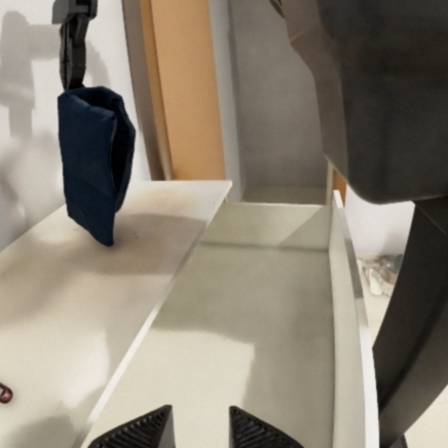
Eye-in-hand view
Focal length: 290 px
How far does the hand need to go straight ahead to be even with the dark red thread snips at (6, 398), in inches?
Along the gripper's pointing direction, the dark red thread snips at (6, 398) lies ahead of the fingertips by 4.8 inches.

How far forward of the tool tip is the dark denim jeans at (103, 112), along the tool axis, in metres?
The forward offset of the dark denim jeans at (103, 112) from the gripper's fingertips along the gripper's pointing direction is 0.229 metres.

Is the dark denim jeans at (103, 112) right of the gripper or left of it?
The dark denim jeans at (103, 112) is positioned to the gripper's left.

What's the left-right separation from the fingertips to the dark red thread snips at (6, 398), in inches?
The left/right displacement of the dark red thread snips at (6, 398) relative to the tool tip is 8.8 inches left.

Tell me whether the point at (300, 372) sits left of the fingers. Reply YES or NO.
NO.

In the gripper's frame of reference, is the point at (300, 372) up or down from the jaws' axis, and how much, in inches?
The up/down move of the end effector in its own frame that lines it up with the point at (300, 372) is 4.4 inches down.

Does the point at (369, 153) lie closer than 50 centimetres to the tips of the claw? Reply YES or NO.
YES.

